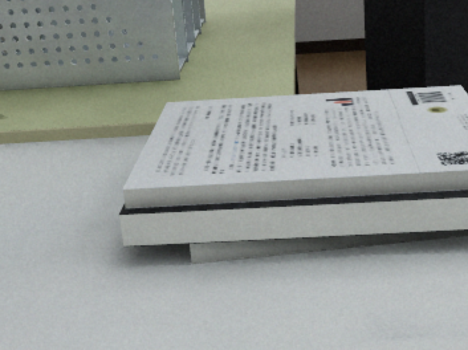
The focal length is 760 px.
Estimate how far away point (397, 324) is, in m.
0.422
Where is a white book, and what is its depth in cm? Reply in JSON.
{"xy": [371, 130], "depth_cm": 56.3}
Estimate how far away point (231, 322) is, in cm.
43.3
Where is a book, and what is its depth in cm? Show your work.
Position in the image: (440, 212)
Opposite edges: (318, 197), (320, 237)
Span in the image = √((320 - 318)² + (237 - 197)²) = 40 px
Real span ≈ 2.6 cm
Distance = focal length × real span / span in the image = 760 × 2.6 / 40 = 49.4 cm
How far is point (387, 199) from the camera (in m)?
0.483
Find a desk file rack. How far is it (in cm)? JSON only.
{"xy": [113, 7], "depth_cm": 84.6}
